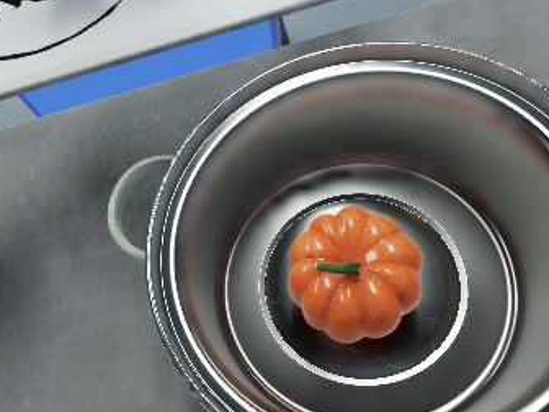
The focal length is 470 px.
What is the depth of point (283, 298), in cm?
32.0
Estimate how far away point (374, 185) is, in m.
0.334
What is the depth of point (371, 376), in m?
0.293
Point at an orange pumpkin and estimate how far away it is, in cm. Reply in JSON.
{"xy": [332, 278], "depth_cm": 26.4}
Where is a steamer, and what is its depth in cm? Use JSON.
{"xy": [499, 224], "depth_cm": 30.3}
